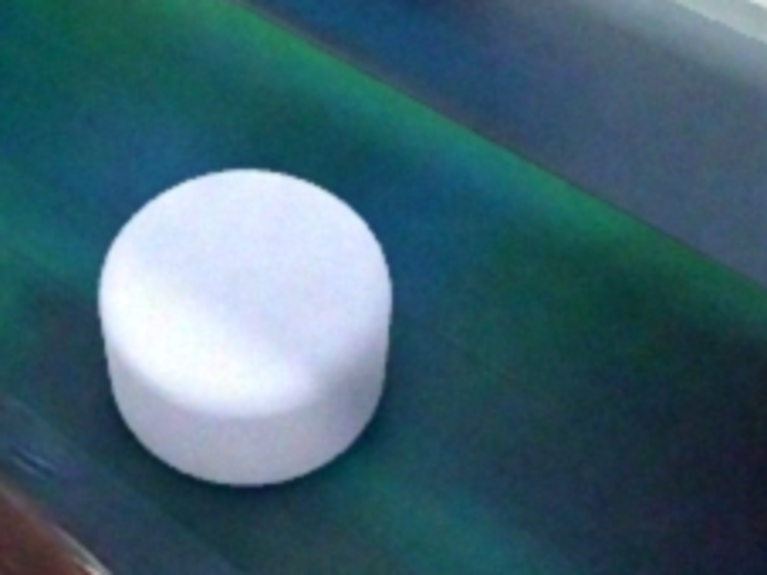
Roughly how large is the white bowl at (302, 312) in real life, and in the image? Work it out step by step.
Actual span ≈ 17.0 cm
Opposite edges: (244, 169), (244, 483)
Span in pixels = 483 − 169 = 314 px
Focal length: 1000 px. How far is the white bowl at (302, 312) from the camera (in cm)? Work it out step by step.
Depth = focal length × actual span ÷ span in pixels = 1000 × 17.0 ÷ 314 = 54.1 cm
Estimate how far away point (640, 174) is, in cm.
12.8
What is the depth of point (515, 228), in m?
0.629
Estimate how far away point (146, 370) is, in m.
0.487
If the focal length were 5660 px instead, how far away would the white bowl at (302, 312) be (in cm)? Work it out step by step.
Depth = focal length × actual span ÷ span in pixels = 5660 × 17.0 ÷ 314 = 306.4 cm
